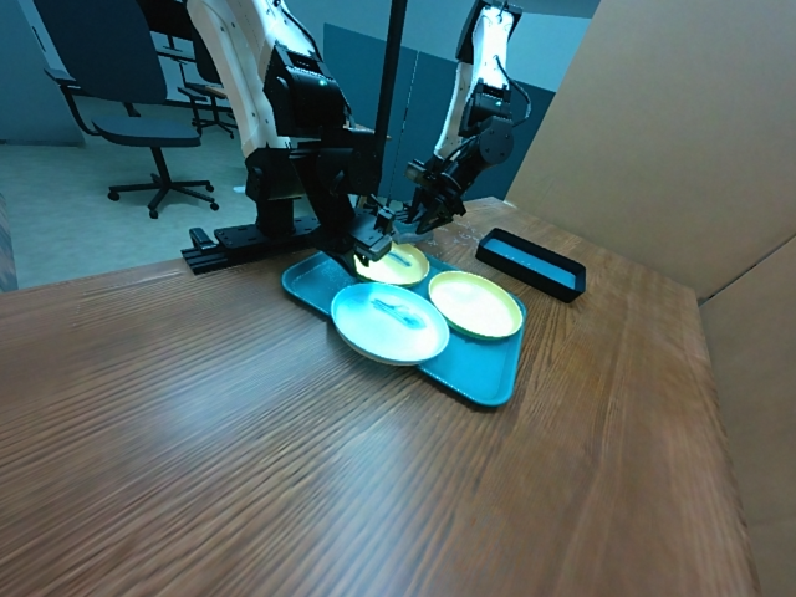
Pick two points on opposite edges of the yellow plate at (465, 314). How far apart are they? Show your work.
Physical size ≈ 18.5 cm
Edge pixels: (429, 283), (518, 328)
Size in pixels = √((518 - 429)² + (328 - 283)²) = 100 px
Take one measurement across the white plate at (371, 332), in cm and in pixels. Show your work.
Physical size ≈ 18.1 cm
Edge pixels: (334, 297), (441, 350)
Size in pixels = √((441 - 334)² + (350 - 297)²) = 119 px
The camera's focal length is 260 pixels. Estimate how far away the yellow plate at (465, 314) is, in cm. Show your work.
Distance from the camera = focal length × physical size / size in pixels = 260 × 18.5 / 100 = 48.1 cm
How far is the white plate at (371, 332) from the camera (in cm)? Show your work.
Distance from the camera = focal length × physical size / size in pixels = 260 × 18.1 / 119 = 39.5 cm
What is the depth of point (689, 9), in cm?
70.0
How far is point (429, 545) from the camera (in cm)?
22.9
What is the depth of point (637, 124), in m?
0.83
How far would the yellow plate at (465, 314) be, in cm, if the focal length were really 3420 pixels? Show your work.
Distance from the camera = focal length × physical size / size in pixels = 3420 × 18.5 / 100 = 632.7 cm
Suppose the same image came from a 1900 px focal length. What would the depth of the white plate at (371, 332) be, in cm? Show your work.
Distance from the camera = focal length × physical size / size in pixels = 1900 × 18.1 / 119 = 289.0 cm
